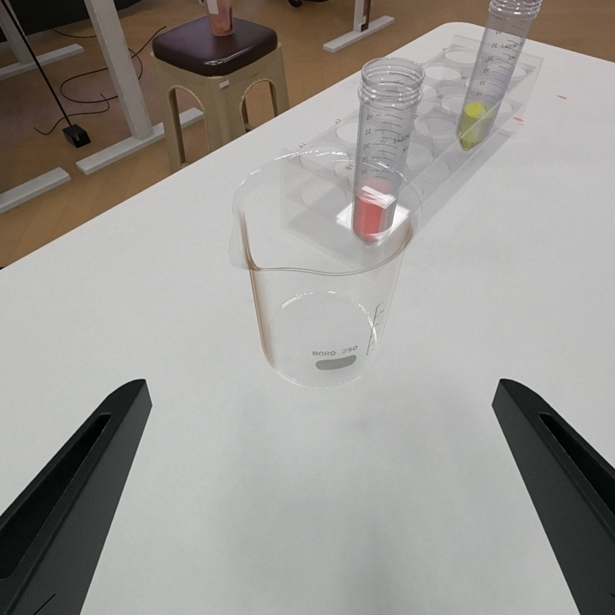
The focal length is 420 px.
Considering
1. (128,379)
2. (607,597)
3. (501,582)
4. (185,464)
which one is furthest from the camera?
(128,379)

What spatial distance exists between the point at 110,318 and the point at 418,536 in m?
0.208

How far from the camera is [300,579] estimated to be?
178 mm

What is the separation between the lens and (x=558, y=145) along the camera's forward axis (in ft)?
1.227

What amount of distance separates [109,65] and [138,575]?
160.2cm

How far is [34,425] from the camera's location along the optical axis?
219mm

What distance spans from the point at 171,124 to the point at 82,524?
1.394 meters

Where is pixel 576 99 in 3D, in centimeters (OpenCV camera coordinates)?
(27.1, -21.0, 42.4)

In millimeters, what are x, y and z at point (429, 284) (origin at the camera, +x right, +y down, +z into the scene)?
(80, -15, 276)

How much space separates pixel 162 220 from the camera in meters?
0.316

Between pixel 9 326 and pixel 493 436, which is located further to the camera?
pixel 9 326

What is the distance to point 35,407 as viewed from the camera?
225 mm

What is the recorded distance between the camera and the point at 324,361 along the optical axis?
20.1 cm

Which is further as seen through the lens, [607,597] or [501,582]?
[501,582]

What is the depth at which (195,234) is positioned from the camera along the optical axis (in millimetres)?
306

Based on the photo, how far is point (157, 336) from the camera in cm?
25.2

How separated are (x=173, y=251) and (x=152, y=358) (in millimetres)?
86
